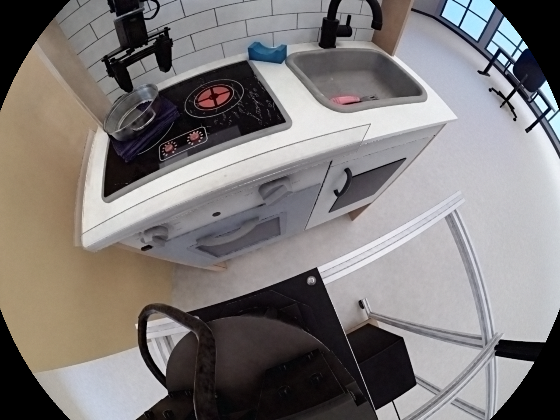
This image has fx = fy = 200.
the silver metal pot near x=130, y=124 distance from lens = 0.192 metres
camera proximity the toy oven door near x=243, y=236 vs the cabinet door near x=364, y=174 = the cabinet door
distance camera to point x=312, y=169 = 0.277 metres
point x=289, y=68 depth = 0.283 metres
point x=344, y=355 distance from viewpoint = 0.156 metres
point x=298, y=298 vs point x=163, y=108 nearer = point x=298, y=298
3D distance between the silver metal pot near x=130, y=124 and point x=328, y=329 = 0.321 metres
